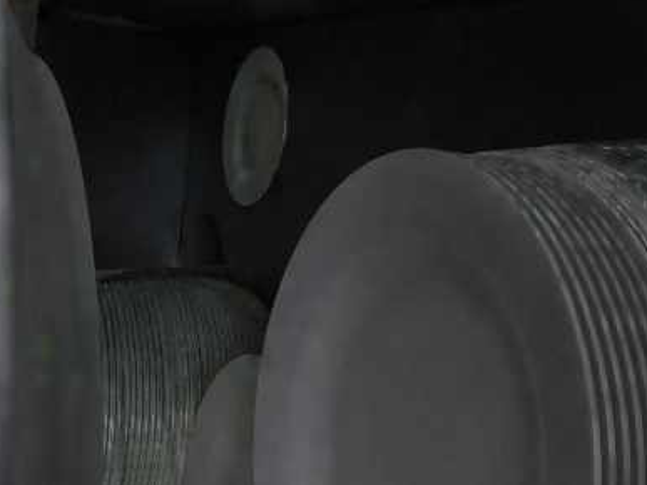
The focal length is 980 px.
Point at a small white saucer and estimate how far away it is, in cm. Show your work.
Location: (249, 109)
Opposite edges: (255, 46), (255, 202)
Span in the image = 202 - 46 = 156 px
True span ≈ 14.6 cm
Distance = focal length · true span / span in the image = 980 · 14.6 / 156 = 91.7 cm
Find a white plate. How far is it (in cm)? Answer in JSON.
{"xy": [422, 387], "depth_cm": 41.3}
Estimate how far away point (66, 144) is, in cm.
14.9
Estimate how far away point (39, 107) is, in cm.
14.0
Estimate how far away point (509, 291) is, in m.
0.346
